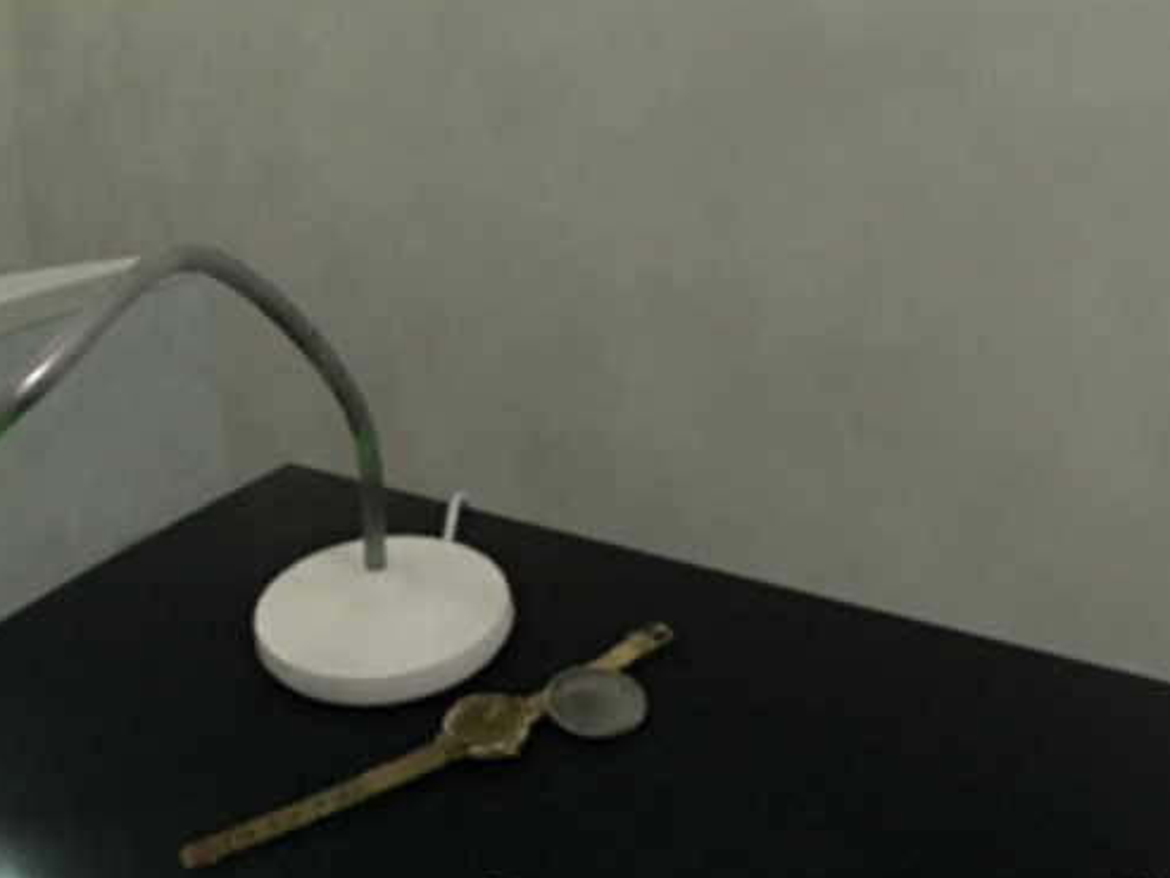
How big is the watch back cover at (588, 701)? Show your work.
Actual size ≈ 3.9 cm
Endpoints: (544, 701), (643, 701)
Apparent size = 643 - 544 = 99 px
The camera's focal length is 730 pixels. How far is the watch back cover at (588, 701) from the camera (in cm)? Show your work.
Distance from the camera = focal length * actual size / apparent size = 730 * 3.9 / 99 = 28.8 cm
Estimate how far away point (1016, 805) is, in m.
0.216
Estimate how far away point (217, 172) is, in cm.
101.6
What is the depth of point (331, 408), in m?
1.101
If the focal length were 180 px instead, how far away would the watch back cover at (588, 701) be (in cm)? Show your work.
Distance from the camera = focal length * actual size / apparent size = 180 * 3.9 / 99 = 7.1 cm
